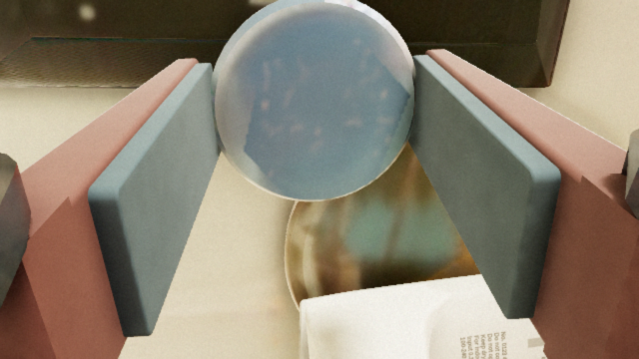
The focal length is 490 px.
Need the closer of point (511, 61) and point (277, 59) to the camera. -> point (277, 59)
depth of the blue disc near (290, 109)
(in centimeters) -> 10.0 centimetres
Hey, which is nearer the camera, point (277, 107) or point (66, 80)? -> point (277, 107)
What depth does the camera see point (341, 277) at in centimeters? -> 16.5 centimetres
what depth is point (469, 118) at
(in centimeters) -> 6.8 centimetres
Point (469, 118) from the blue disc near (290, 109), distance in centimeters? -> 4.2 centimetres
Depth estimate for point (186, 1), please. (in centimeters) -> 11.9 centimetres
